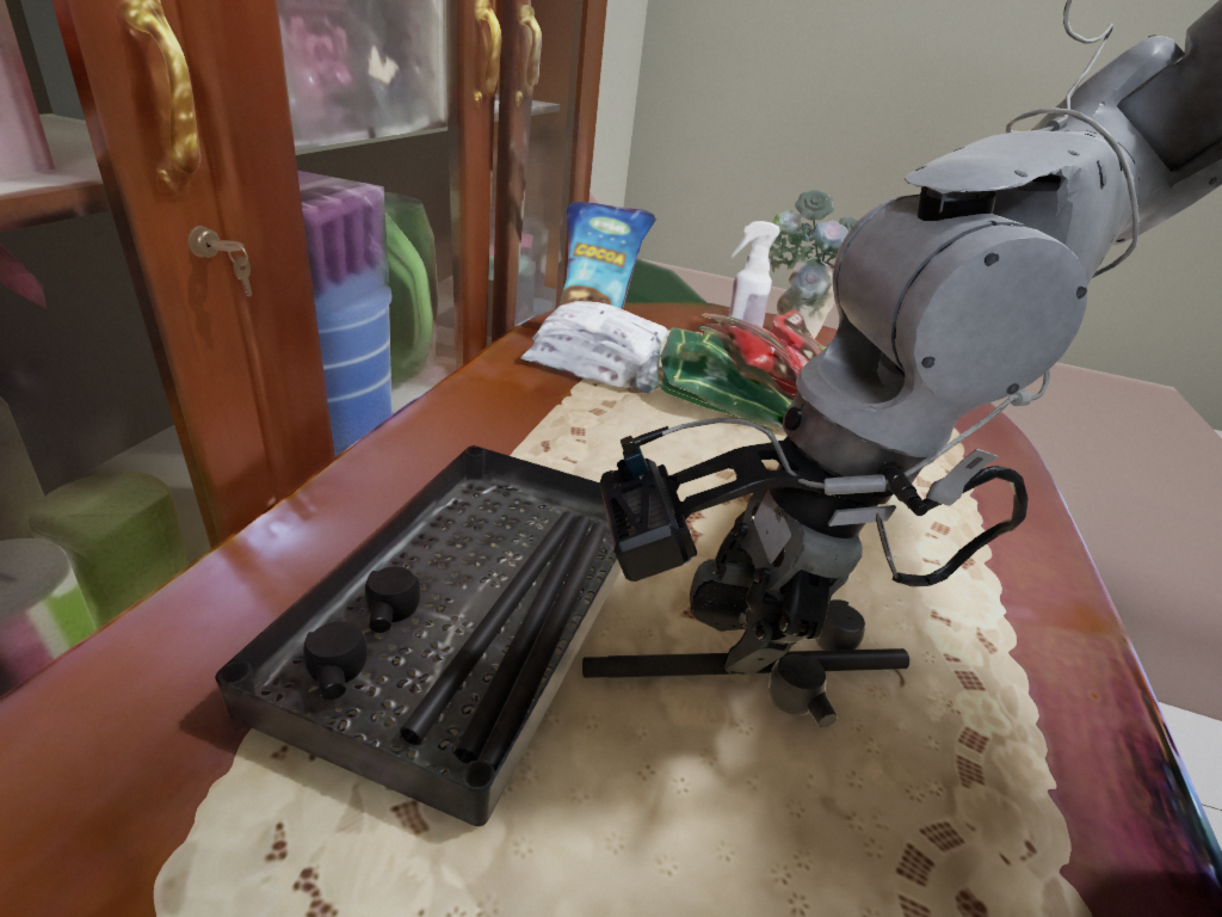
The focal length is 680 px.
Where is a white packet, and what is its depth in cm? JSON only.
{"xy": [633, 354], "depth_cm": 77.3}
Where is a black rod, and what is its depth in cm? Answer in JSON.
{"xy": [612, 666], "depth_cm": 43.1}
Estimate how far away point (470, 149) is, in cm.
75.4
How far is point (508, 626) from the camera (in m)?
0.461
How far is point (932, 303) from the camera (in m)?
0.275
